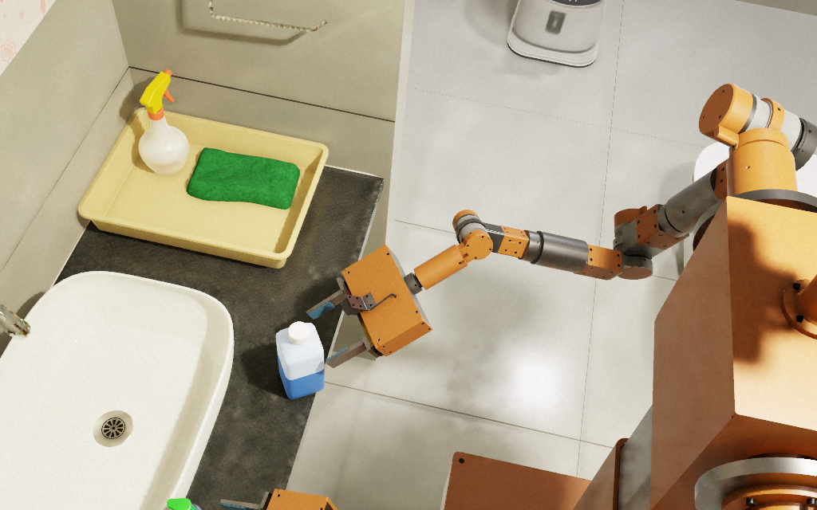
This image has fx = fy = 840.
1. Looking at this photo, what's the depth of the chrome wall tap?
About 1.13 m.
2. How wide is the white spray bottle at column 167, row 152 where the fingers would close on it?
About 0.10 m.
